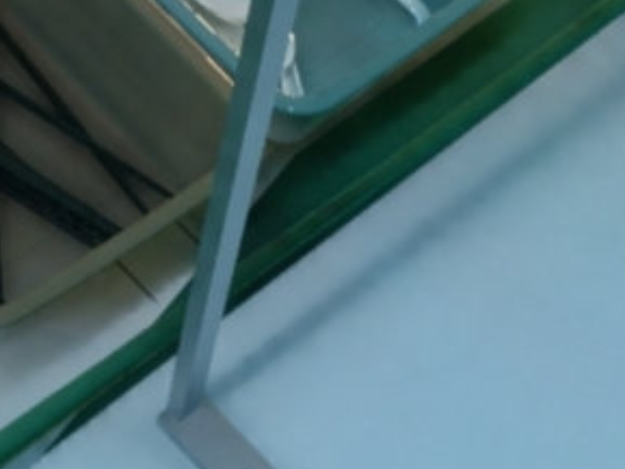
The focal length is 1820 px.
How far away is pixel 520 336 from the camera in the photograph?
45.76 inches

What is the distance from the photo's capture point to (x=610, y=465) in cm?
112.6

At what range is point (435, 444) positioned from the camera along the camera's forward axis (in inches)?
43.94

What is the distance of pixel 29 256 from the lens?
113.2cm

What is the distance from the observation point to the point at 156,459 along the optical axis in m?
1.08

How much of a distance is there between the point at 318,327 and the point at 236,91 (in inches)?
14.52

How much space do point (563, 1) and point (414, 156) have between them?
19.0cm

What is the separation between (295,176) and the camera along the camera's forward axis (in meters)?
1.19

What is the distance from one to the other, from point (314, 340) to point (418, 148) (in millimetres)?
156

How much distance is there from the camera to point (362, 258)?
3.849 feet

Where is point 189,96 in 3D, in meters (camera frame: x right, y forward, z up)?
(-0.075, 1.128, 0.085)

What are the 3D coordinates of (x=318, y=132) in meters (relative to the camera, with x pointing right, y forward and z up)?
(0.004, 1.216, 0.068)

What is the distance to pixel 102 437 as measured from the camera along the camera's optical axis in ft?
3.56

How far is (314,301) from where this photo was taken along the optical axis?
1.15m

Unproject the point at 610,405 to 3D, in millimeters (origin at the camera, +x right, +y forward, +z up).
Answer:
(189, 1147, -109)
